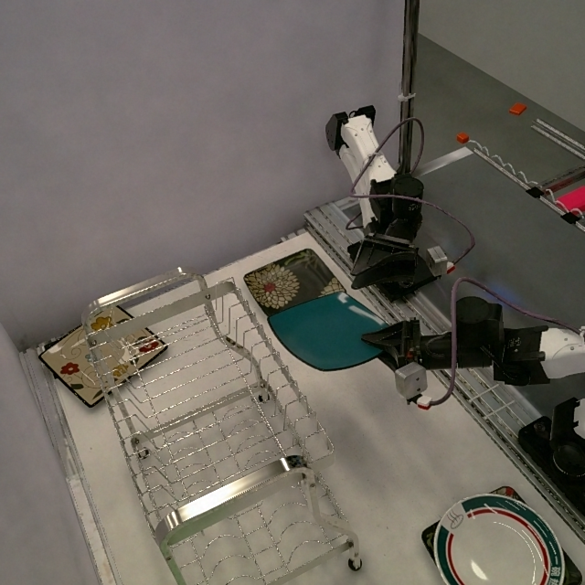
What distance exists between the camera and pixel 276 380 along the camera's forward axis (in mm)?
1386

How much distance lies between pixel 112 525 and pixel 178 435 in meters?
0.21

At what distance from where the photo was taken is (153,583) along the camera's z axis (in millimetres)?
1118

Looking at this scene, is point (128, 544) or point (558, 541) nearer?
point (558, 541)

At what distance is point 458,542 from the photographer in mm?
1102

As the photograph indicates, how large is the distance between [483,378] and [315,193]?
2.199ft

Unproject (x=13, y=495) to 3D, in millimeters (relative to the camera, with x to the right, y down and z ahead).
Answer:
(-364, 265, 852)

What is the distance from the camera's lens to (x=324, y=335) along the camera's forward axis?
1127mm

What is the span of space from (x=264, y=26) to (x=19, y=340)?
0.92 meters

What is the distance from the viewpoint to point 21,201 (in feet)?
4.38

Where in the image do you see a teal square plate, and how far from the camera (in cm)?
(301, 326), 114.3 cm

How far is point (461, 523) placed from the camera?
3.677 feet

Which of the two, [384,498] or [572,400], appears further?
[384,498]

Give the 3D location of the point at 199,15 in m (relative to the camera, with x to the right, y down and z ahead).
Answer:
(-0.180, -0.539, 1.271)

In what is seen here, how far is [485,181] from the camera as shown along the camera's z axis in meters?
1.78

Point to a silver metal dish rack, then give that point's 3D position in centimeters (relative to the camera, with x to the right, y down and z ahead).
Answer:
(193, 524), at (-12.1, 28.2, 79.7)

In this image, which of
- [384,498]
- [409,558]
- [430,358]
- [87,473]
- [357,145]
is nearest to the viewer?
[430,358]

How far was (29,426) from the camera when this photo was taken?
1.20m

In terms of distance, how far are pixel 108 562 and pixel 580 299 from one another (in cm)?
112.1
